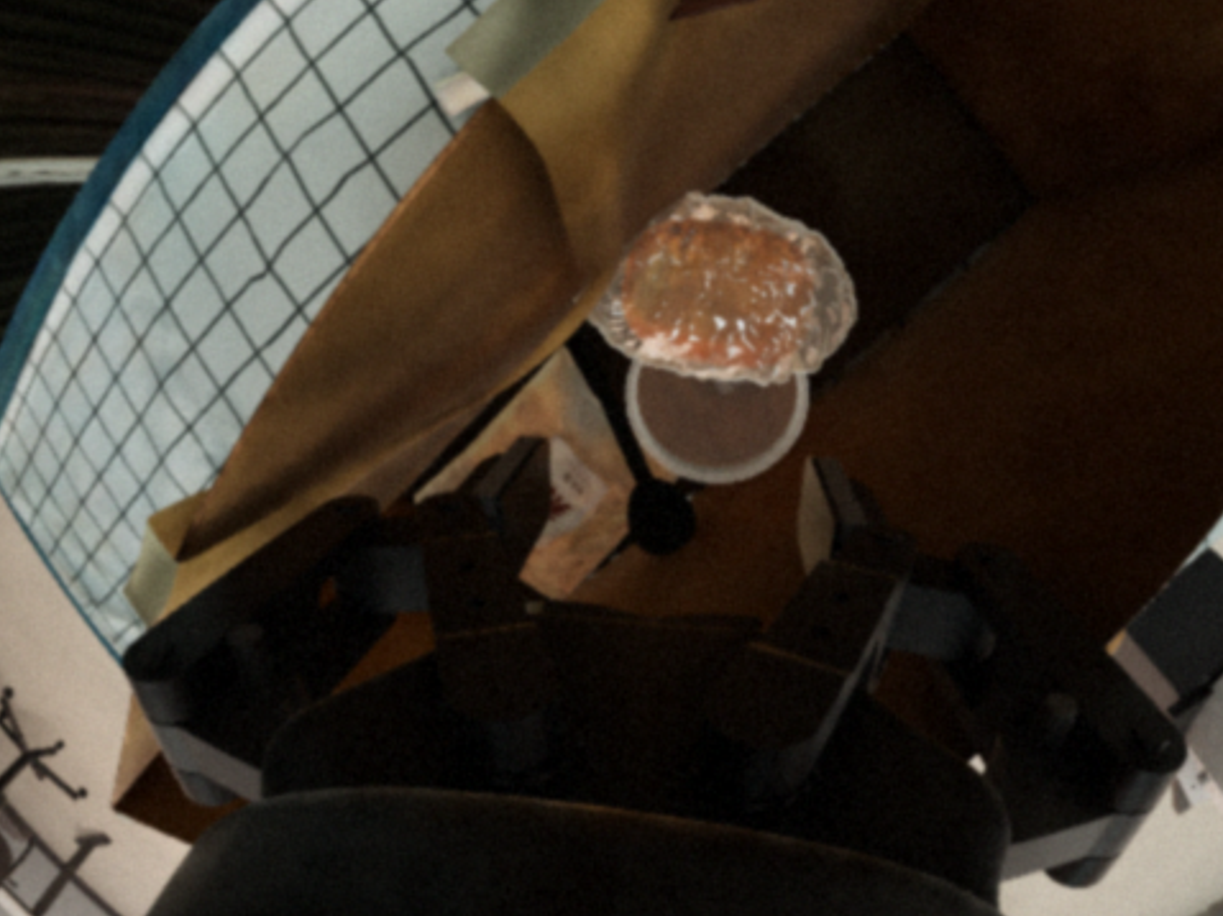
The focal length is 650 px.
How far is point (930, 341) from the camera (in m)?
0.281
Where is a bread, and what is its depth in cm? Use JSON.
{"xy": [743, 315], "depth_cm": 23.9}
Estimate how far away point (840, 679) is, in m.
0.063
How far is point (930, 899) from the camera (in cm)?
2.6
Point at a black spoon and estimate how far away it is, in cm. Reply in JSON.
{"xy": [648, 515], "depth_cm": 31.6}
